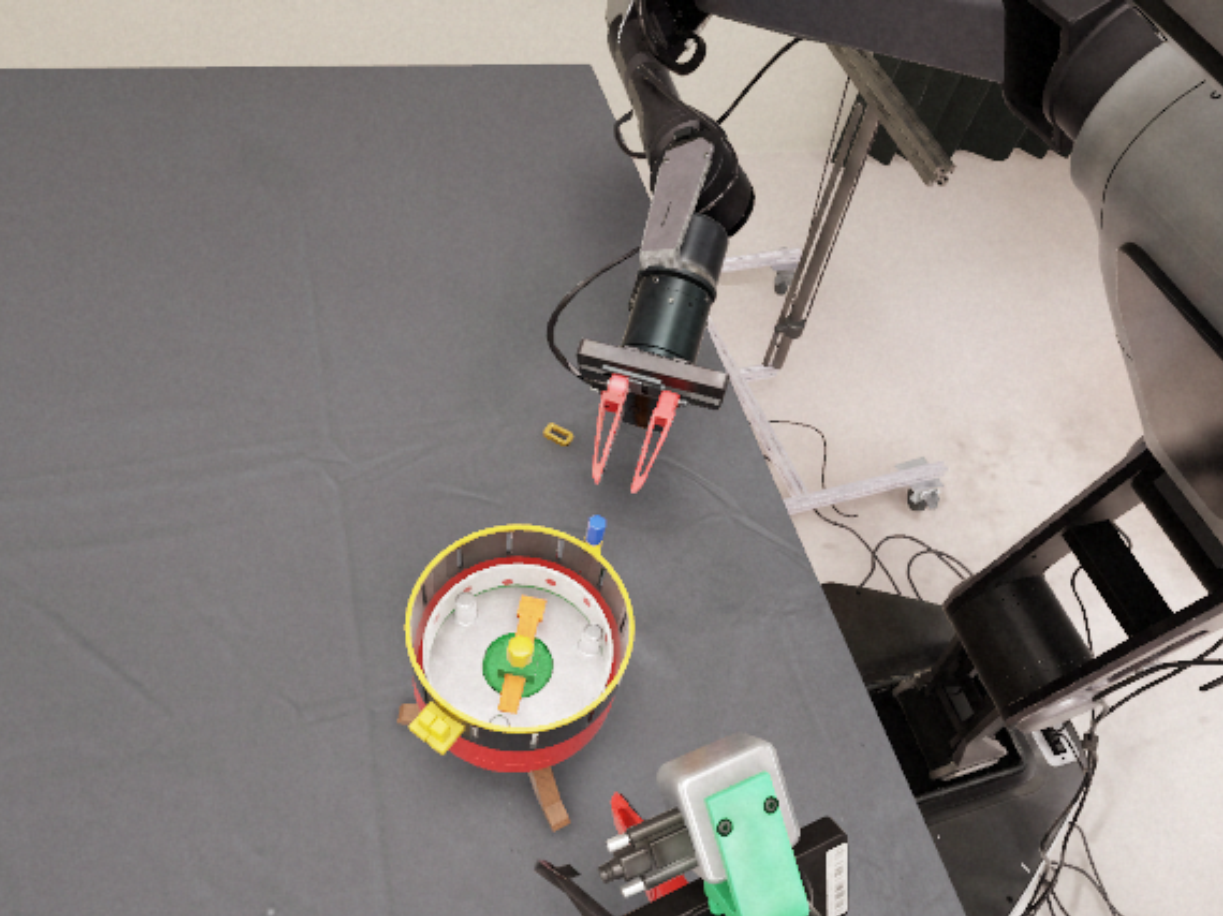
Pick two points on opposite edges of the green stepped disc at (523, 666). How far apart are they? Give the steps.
True span ≈ 4.8 cm
Edges: (482, 666), (550, 666)
Apparent span = 550 − 482 = 68 px
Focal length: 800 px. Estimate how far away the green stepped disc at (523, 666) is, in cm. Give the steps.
Depth = focal length × true span / apparent span = 800 × 4.8 / 68 = 56.5 cm
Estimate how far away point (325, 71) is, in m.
1.140
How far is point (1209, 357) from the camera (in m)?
0.429
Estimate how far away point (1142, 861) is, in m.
1.658
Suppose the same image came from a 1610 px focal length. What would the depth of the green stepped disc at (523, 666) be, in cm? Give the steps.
Depth = focal length × true span / apparent span = 1610 × 4.8 / 68 = 113.6 cm
